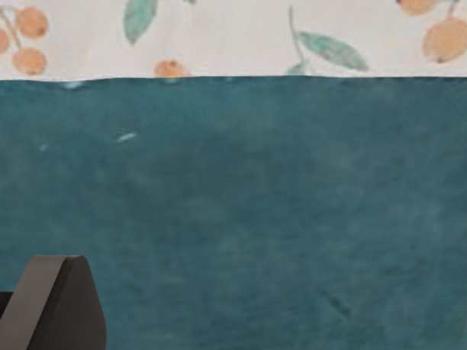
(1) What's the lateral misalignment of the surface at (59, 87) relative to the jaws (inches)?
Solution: Looks like 5.8 in left.
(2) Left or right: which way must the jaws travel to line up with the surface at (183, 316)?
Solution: Pretty sure it's left.
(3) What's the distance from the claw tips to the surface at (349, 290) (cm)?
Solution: That's about 40.9 cm.
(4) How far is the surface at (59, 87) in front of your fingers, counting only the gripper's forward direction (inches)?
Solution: Close to 10.8 in.
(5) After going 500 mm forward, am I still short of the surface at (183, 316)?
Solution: no
